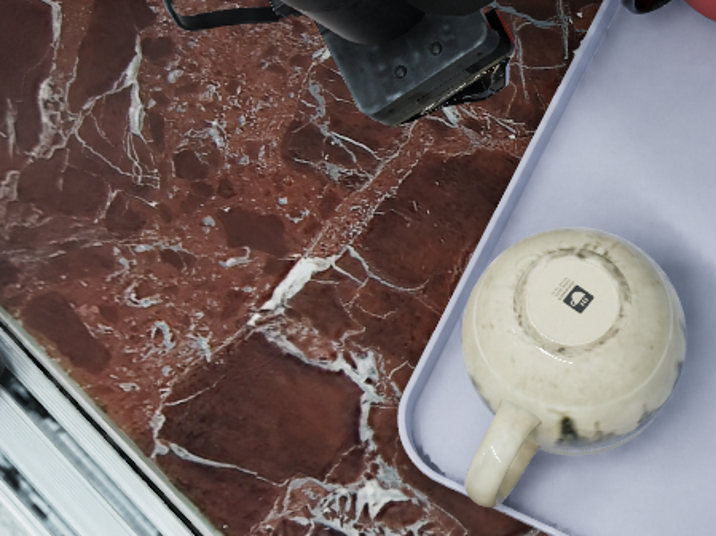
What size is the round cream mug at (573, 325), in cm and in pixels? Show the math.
Real size ≈ 10.6 cm
Opposite edges: (571, 226), (576, 455)
Size in the image = sqrt((576 - 571)^2 + (455 - 226)^2) = 229 px
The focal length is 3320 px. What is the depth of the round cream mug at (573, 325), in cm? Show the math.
Distance = focal length * real size / size in the image = 3320 * 10.6 / 229 = 153.7 cm
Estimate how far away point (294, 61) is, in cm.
166.9
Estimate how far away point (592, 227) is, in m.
1.615
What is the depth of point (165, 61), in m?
1.676
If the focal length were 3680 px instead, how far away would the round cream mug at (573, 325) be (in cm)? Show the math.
Distance = focal length * real size / size in the image = 3680 * 10.6 / 229 = 170.3 cm
